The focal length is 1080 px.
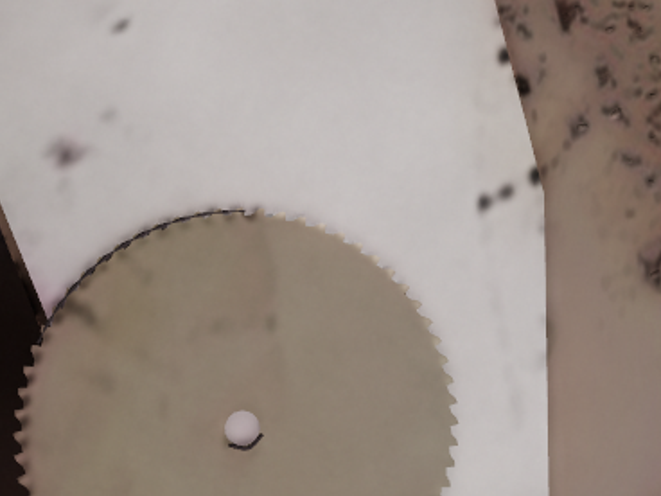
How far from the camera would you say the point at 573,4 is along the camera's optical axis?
0.793 meters

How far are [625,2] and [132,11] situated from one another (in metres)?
0.360

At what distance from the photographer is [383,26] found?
77.2 cm

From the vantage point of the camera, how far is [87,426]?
2.412ft

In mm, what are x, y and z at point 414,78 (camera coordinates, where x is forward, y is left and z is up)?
(772, -60, 122)

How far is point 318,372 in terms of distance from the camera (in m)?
0.749

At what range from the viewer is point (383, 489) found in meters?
0.747

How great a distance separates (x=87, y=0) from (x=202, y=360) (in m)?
0.259

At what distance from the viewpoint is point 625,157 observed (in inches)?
31.03

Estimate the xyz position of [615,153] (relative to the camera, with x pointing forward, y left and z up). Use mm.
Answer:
(788, -211, 70)

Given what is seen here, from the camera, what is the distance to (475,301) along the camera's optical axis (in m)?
0.764

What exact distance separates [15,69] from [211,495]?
0.319 metres

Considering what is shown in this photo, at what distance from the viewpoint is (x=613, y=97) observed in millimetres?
791

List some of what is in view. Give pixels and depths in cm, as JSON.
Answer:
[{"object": "circular saw blade", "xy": [128, 327], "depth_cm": 74.2}, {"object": "thin pale board", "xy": [135, 60], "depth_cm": 75.7}]

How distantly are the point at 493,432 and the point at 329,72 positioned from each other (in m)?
0.280
